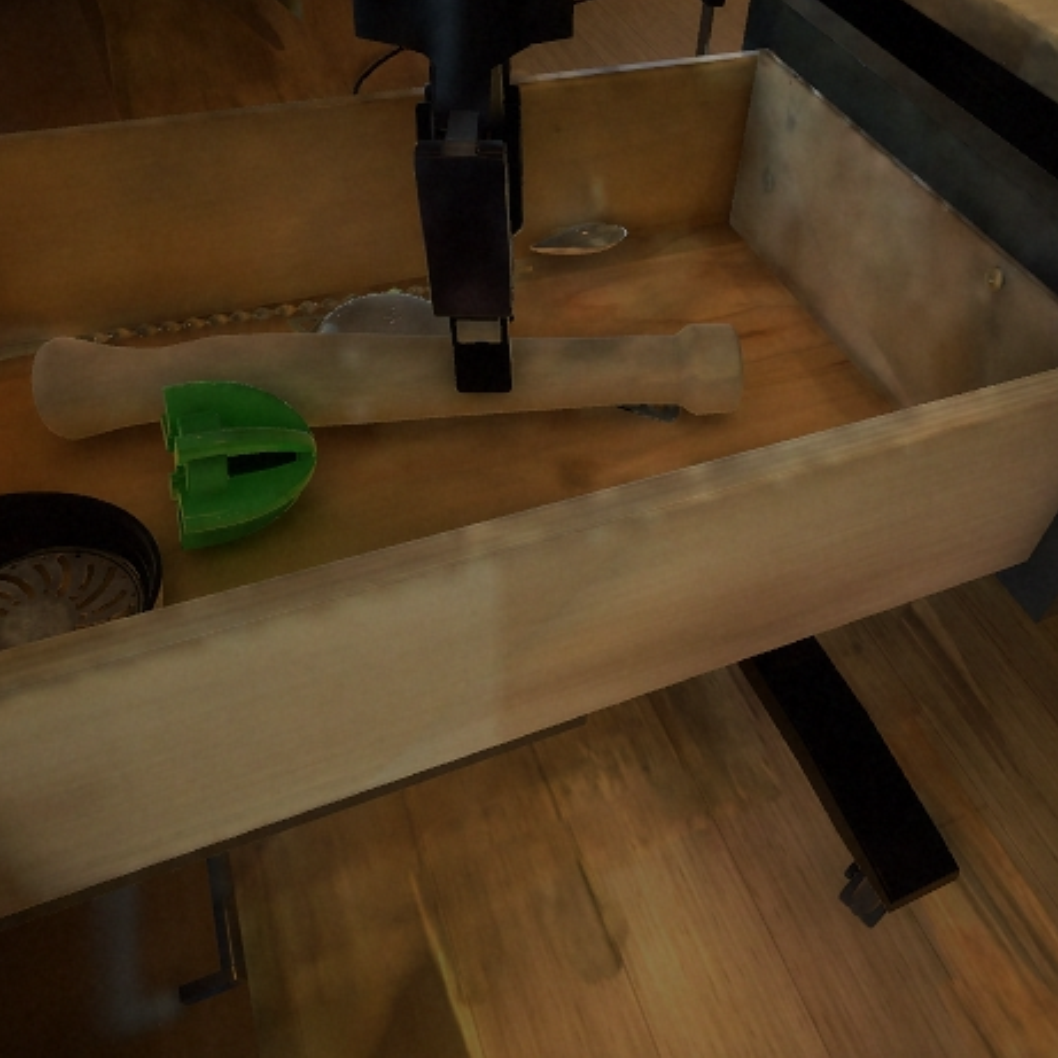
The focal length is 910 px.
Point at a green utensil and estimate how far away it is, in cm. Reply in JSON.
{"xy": [228, 437], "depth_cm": 31.2}
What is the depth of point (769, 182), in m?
0.47
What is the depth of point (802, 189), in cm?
45.0
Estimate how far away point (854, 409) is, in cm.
42.5
